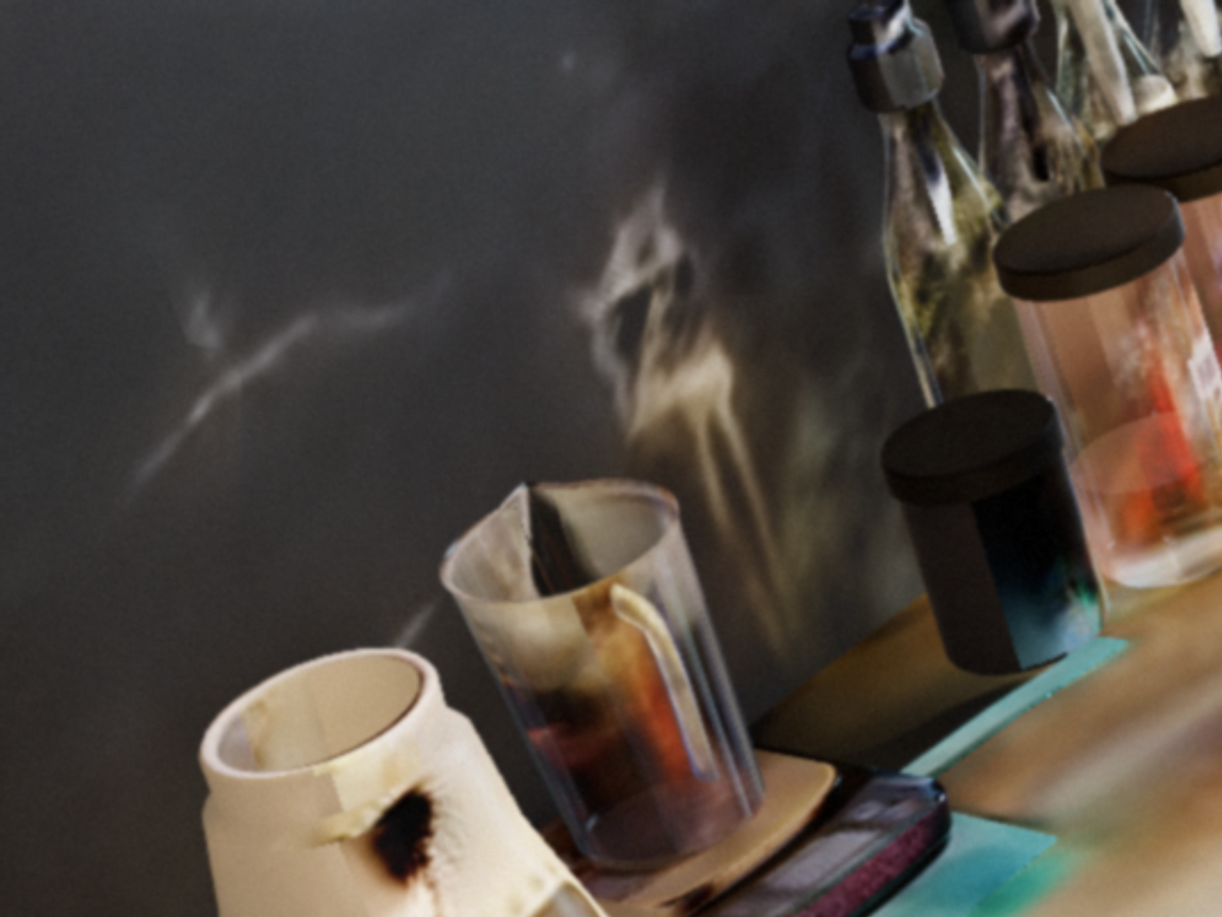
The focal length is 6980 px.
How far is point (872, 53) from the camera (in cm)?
336.5
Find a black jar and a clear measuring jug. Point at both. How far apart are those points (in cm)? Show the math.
Black jar: pixel (975, 563), depth ≈ 334.5 cm
Clear measuring jug: pixel (636, 642), depth ≈ 317.0 cm
Offset in the image plane ≈ 16.1 cm
Depth offset = 334.5 - 317.0 = 17.5 cm
Total distance = √(offset in the image plane² + depth offset²) = √(16.1² + 17.5²) = 23.8 cm
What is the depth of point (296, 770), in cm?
304.3
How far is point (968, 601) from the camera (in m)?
3.358
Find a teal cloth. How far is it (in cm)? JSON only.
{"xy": [1002, 856], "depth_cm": 320.4}
